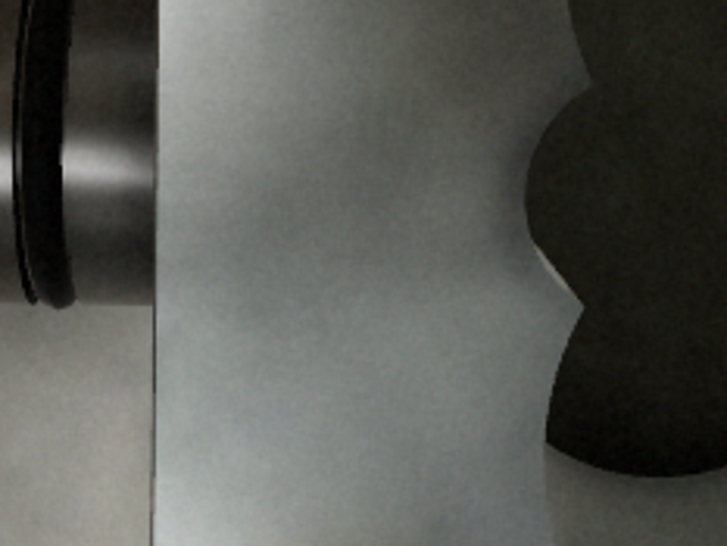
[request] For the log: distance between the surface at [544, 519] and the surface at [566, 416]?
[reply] Best guess: 7.3 centimetres.
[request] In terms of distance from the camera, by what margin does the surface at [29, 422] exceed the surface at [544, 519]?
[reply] 6.8 centimetres, approximately.
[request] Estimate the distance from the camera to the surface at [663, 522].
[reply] About 18.3 centimetres.
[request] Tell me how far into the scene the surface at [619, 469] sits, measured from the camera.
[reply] I'd say 20.0 centimetres.
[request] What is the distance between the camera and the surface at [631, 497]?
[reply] 19.0 centimetres from the camera.
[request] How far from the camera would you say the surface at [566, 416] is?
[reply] It's roughly 19.9 centimetres from the lens.
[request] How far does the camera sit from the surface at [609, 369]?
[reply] 19.8 centimetres from the camera.
